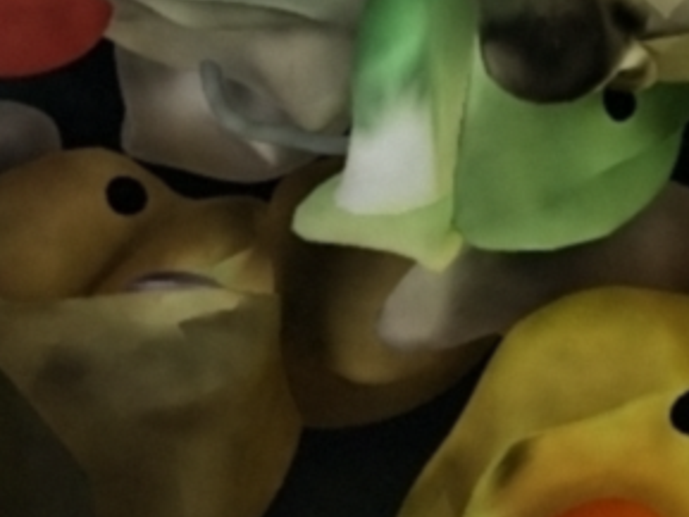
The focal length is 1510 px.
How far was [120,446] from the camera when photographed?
0.130 meters

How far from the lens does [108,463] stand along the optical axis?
0.430ft

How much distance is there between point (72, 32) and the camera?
13.8 centimetres

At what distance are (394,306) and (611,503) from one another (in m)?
0.039

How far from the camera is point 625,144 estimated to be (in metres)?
0.125

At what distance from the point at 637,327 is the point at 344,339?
1.37 inches

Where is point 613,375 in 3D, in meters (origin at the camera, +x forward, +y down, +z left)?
(0.105, 0.008, -0.019)

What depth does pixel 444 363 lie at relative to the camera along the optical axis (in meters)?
0.141

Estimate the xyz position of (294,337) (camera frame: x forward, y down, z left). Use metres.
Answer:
(0.136, 0.007, 0.004)

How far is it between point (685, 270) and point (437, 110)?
2.4cm

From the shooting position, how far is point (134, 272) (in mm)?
149

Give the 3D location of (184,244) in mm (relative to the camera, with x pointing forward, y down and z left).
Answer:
(151, -1, 16)

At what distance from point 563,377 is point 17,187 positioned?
65 mm

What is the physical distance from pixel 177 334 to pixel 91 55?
0.066 m

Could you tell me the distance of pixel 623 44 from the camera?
0.346 feet

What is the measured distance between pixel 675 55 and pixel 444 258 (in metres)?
0.022

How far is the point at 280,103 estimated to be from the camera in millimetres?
145

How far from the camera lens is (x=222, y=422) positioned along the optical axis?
12.9 cm
